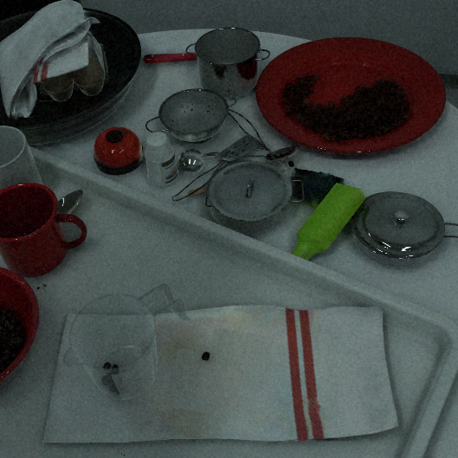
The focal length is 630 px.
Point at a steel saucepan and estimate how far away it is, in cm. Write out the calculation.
Location: (222, 67)
Endpoints: (200, 82), (258, 38)
Size in pixels = √((258 − 200)² + (82 − 38)²) = 73 px
Real size ≈ 10.6 cm
Depth = focal length × real size ÷ size in pixels = 630 × 10.6 ÷ 73 = 91.5 cm
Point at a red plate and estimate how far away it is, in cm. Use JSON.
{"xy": [375, 55], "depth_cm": 95.5}
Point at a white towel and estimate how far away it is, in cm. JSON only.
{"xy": [54, 35], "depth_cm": 92.5}
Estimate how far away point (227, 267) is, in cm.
73.7
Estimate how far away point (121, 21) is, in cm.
101.6
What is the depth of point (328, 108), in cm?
90.1
